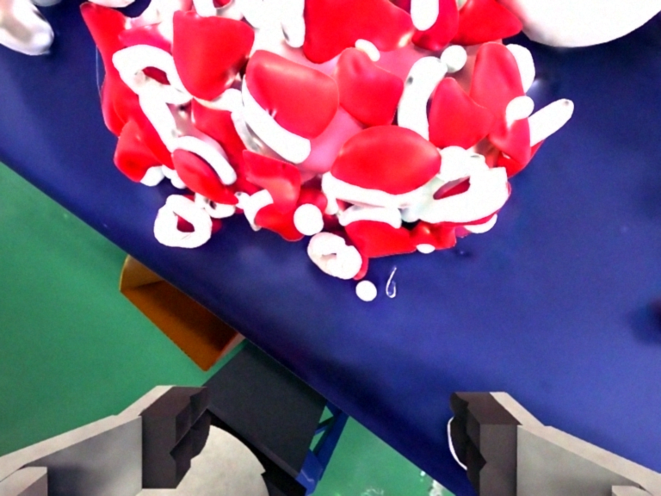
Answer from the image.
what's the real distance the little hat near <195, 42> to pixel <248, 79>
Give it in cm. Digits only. 5.3
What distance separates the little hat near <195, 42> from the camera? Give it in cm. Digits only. 16.4
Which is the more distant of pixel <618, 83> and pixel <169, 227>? pixel <169, 227>
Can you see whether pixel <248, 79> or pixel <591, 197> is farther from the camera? pixel <591, 197>
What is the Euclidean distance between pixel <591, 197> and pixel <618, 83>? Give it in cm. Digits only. 6.8
